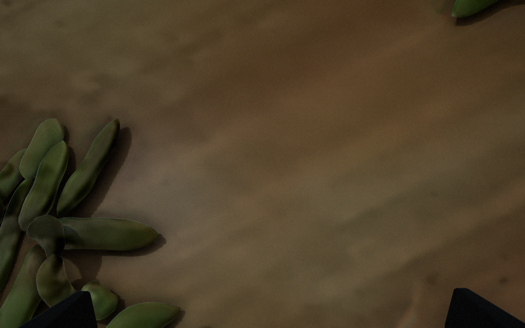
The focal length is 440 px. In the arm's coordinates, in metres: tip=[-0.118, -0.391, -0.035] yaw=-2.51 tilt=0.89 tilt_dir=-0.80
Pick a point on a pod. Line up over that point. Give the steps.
Pod: at (112, 231)
Spot straight below the gripper: (291, 323)
Gap right in the image ≈ -0.069 m
Gap up in the image ≈ 0.032 m
Image right, in the arm's axes = (cos(yaw), sin(yaw)) = (cos(-2.51), sin(-2.51)) = (-0.807, -0.590)
Image up, in the arm's axes = (-sin(yaw), cos(yaw)) = (0.590, -0.807)
Move = gap right · image right + gap up · image up = -0.069 · (-0.807, -0.590) + 0.032 · (0.590, -0.807) = (0.075, 0.015) m
Target = tip + move = (-0.118, -0.391) + (0.075, 0.015) = (-0.043, -0.376) m
Length of the move = √(0.075² + 0.015²) = 0.076 m
Lined up before the move (within 0.02 m)? 0.076 ≥ 0.02, so no
